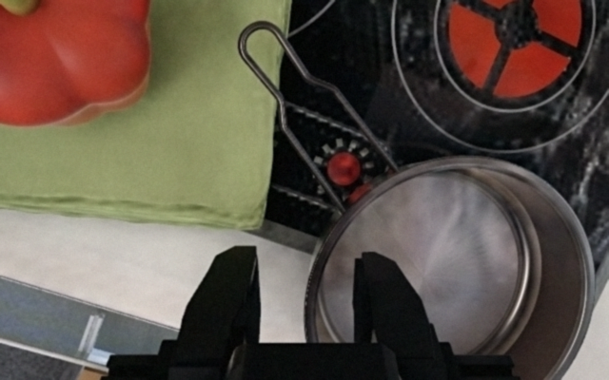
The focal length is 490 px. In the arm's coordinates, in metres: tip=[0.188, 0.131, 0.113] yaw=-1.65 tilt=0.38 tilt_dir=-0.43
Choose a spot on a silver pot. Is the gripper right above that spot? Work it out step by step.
Silver pot: pixel (521, 260)
Where the gripper would land: (299, 249)
Error right in the picture ≈ 0.087 m
Error up in the picture ≈ -0.007 m
Picture right, in the arm's axes = (cos(yaw), sin(yaw)) = (cos(-1.65), sin(-1.65)) = (-0.079, -0.997)
Picture up, in the arm's axes = (-sin(yaw), cos(yaw)) = (0.997, -0.079)
Move = error right × picture right + error up × picture up = 0.087 × (-0.079, -0.997) + (-0.007) × (0.997, -0.079) = (-0.014, -0.086) m
Goal = tip + move = (0.188, 0.131) + (-0.014, -0.086) = (0.174, 0.045) m
Length of the move = √((-0.014)² + (-0.086)²) = 0.087 m
Lined up (within 0.02 m)? 0.087 ≥ 0.02, so no
